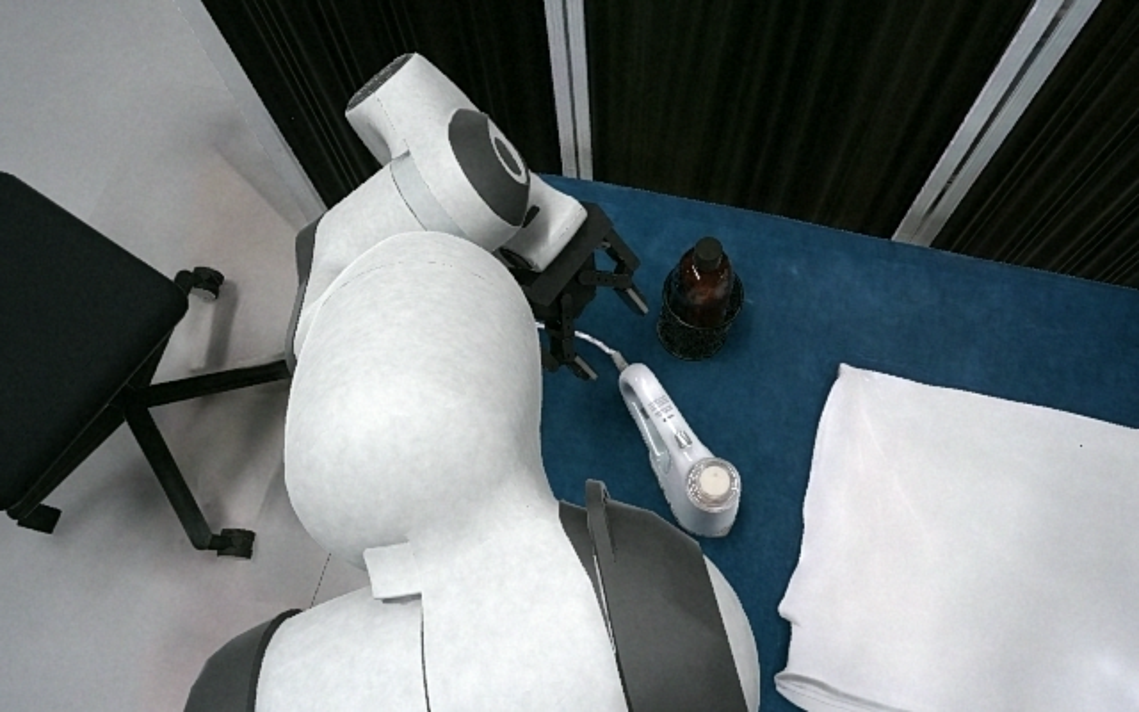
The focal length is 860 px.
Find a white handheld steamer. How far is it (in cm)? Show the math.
Location: (675, 447)
Endpoints: (640, 363), (725, 534)
Size in pixels = sqrt((725 - 640)**2 + (534 - 363)**2) = 191 px
True size ~ 21.1 cm
Distance from the camera = focal length * true size / size in pixels = 860 * 21.1 / 191 = 95.0 cm
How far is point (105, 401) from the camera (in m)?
1.31
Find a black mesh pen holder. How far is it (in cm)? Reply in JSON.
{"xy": [664, 340], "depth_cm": 103.1}
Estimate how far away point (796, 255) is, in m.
1.08
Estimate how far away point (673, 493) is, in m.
0.94
